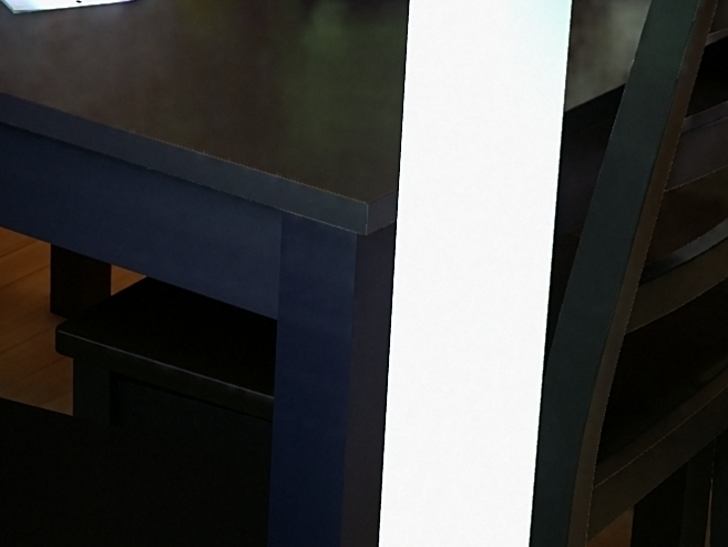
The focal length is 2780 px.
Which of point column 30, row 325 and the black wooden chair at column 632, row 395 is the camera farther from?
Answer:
point column 30, row 325
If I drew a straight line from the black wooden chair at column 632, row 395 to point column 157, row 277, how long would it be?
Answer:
0.48 metres
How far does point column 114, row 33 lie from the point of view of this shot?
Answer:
2.06 metres
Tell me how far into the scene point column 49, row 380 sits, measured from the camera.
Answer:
3.23 metres
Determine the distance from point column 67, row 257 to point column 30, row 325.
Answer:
0.09 metres
